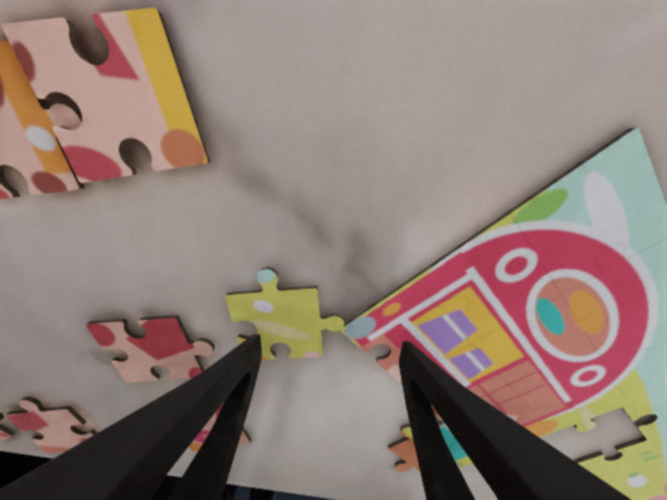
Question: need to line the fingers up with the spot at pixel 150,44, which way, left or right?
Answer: Left, I think.

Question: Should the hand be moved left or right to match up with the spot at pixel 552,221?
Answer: I'm going with right.

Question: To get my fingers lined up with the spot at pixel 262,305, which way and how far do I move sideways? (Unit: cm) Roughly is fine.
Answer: 4 centimetres left or so.

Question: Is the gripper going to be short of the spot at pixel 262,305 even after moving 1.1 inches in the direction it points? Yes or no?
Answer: no

